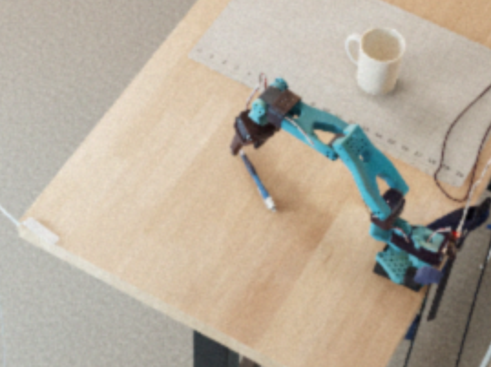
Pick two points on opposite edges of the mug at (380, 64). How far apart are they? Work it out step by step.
Physical size ≈ 11.1 cm
Edge pixels: (371, 29), (387, 91)
Apparent size = √((387 - 371)² + (91 - 29)²) = 64 px
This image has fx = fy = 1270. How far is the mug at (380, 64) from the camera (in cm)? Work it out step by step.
Depth = focal length × physical size / apparent size = 1270 × 11.1 / 64 = 220.3 cm
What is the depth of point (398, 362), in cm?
290.1
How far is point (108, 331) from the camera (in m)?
2.90
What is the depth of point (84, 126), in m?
3.23
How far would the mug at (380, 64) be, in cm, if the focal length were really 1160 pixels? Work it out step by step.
Depth = focal length × physical size / apparent size = 1160 × 11.1 / 64 = 201.2 cm
